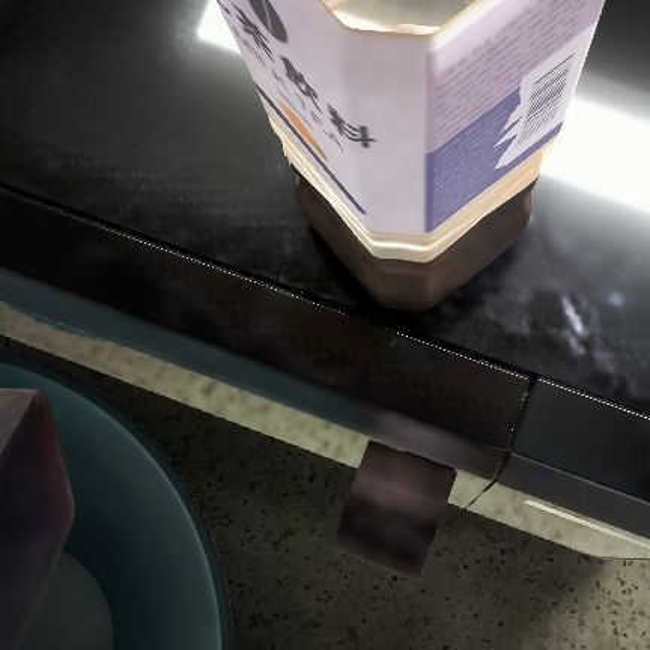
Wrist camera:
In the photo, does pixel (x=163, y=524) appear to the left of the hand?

yes

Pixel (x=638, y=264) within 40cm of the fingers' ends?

yes

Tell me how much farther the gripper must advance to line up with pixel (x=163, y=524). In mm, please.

Approx. 269mm.

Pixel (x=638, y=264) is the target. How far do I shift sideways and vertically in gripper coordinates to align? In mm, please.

71mm to the right, then 65mm down.

